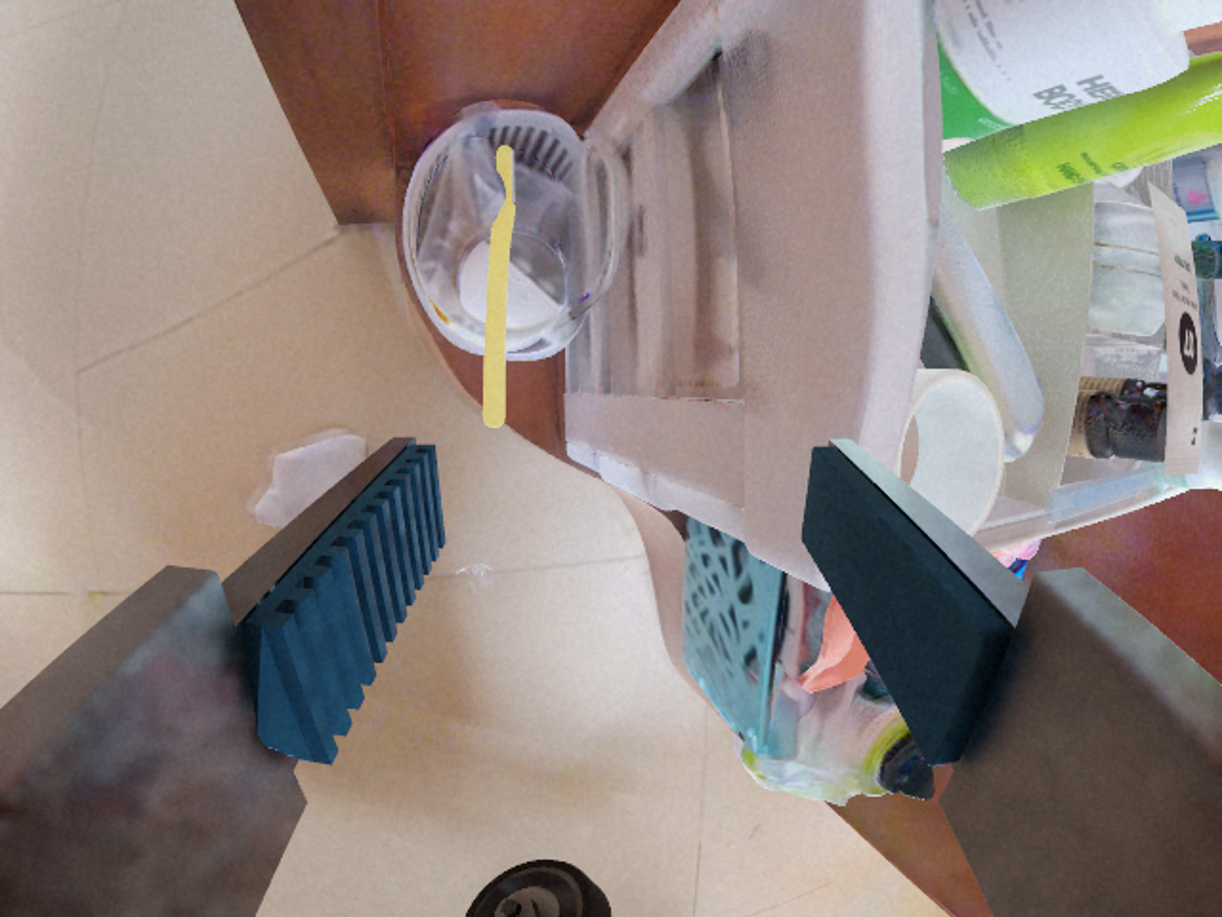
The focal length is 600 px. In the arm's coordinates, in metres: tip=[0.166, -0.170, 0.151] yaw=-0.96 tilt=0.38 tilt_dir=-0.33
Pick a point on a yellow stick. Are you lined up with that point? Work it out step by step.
Yellow stick: pixel (491, 388)
Going straight down, the gripper lands at: (487, 420)
Gap right in the image ≈ 0.002 m
Gap up in the image ≈ 0.015 m
Image right, in the arm's axes = (cos(yaw), sin(yaw)) = (cos(-0.96), sin(-0.96)) = (0.574, -0.819)
Image up, in the arm's axes = (-sin(yaw), cos(yaw)) = (0.819, 0.574)
Move = gap right × image right + gap up × image up = 0.002 × (0.574, -0.819) + 0.015 × (0.819, 0.574) = (0.013, 0.007) m
New position = tip + move = (0.166, -0.170) + (0.013, 0.007) = (0.179, -0.163) m
Distance to move = √(0.013² + 0.007²) = 0.015 m
Lined up (within 0.02 m)? 0.015 < 0.02, so yes
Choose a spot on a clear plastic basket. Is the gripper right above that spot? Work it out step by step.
Clear plastic basket: pixel (478, 119)
Going straight down, the gripper lands at: (487, 420)
Gap right in the image ≈ -0.007 m
Gap up in the image ≈ 0.155 m
Image right, in the arm's axes = (cos(yaw), sin(yaw)) = (cos(-0.96), sin(-0.96)) = (0.574, -0.819)
Image up, in the arm's axes = (-sin(yaw), cos(yaw)) = (0.819, 0.574)
Move = gap right × image right + gap up × image up = -0.007 × (0.574, -0.819) + 0.155 × (0.819, 0.574) = (0.123, 0.095) m
New position = tip + move = (0.166, -0.170) + (0.123, 0.095) = (0.289, -0.075) m
Distance to move = √(0.123² + 0.095²) = 0.155 m
Lined up (within 0.02 m)? 0.155 ≥ 0.02, so no
